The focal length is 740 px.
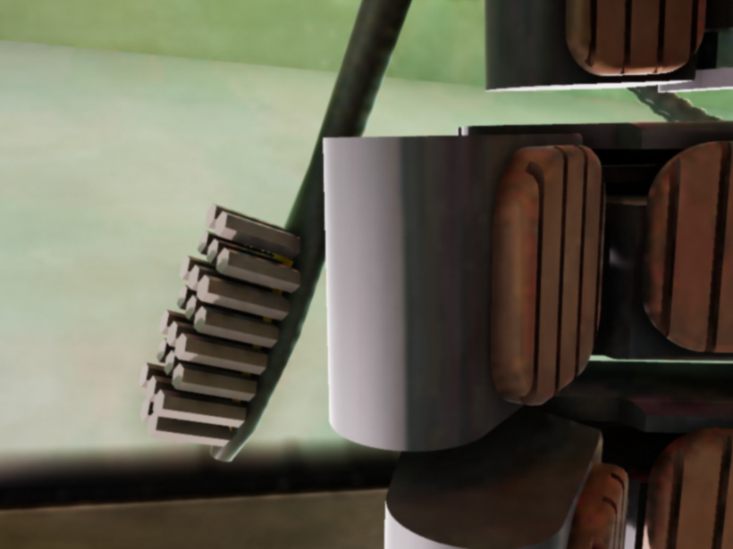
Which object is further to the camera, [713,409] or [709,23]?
[709,23]

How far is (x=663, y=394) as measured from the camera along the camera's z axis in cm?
6.8

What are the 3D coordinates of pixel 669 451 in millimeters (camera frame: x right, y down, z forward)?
(26, 15, 64)

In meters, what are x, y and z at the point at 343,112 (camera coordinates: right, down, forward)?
(-0.003, -0.018, 0.084)

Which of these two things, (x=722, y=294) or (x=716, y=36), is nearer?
(x=722, y=294)

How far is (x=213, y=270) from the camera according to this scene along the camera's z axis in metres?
0.085

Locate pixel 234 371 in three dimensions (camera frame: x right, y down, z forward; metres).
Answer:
(-0.016, 0.012, 0.089)

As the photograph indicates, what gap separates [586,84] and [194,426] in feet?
0.195

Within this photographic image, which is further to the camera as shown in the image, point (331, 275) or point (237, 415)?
point (237, 415)

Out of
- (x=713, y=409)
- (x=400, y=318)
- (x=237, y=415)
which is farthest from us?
(x=237, y=415)

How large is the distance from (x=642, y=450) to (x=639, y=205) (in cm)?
2.5

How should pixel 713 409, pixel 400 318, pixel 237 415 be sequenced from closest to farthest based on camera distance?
pixel 400 318 < pixel 713 409 < pixel 237 415

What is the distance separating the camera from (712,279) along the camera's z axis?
0.063 meters

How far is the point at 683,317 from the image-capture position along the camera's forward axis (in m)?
0.063

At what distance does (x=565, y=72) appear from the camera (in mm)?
81

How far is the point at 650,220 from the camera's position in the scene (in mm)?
62

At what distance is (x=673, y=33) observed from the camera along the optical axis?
8.1cm

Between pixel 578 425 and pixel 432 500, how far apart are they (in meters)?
0.019

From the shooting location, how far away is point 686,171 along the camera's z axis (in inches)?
2.38

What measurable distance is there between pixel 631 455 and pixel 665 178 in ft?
0.089

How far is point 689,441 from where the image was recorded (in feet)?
0.207

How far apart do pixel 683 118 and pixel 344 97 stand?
12.6cm
